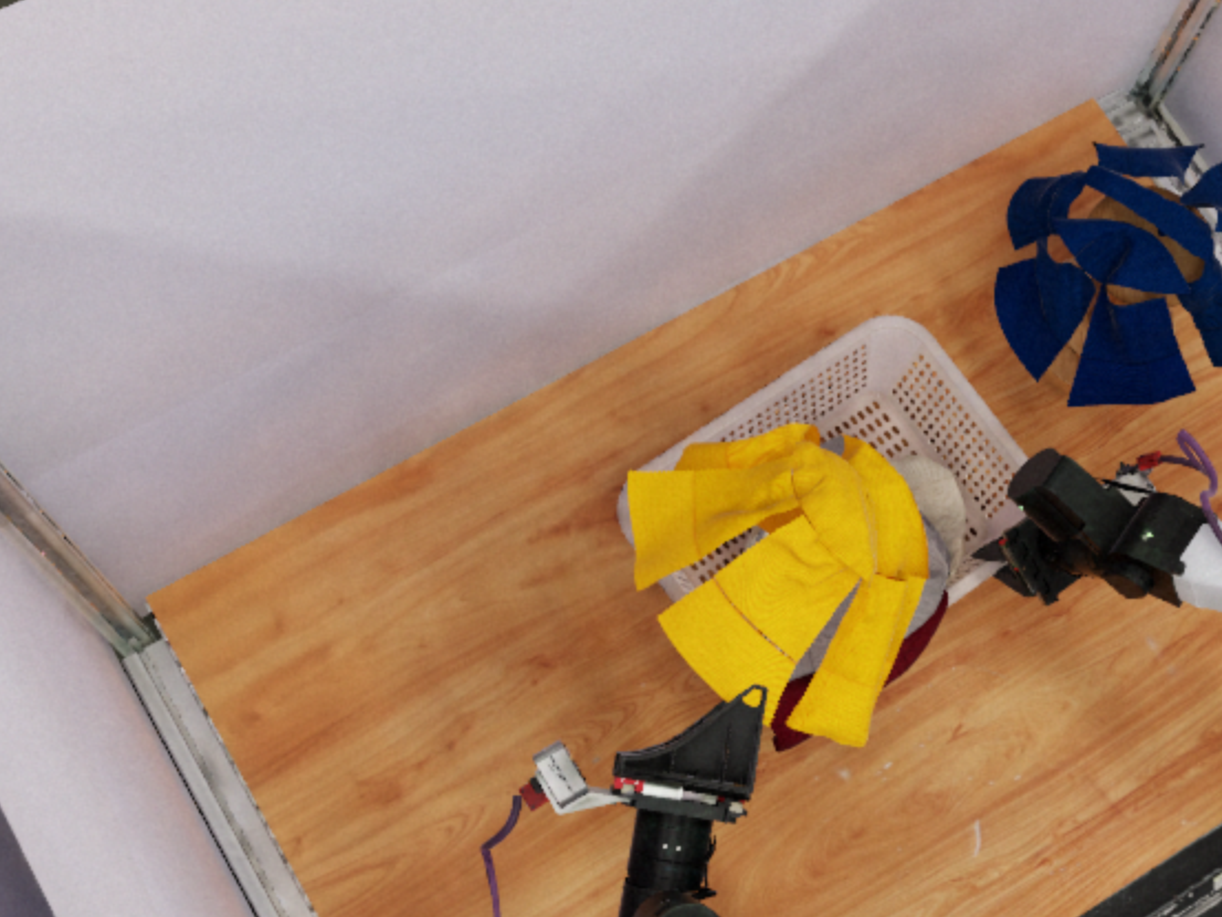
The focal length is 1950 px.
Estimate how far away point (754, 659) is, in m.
1.454
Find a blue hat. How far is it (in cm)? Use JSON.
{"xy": [1117, 356], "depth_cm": 183.6}
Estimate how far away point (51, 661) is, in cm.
132.5
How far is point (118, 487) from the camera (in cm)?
157.8
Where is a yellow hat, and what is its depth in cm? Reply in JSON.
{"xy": [677, 518], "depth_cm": 151.8}
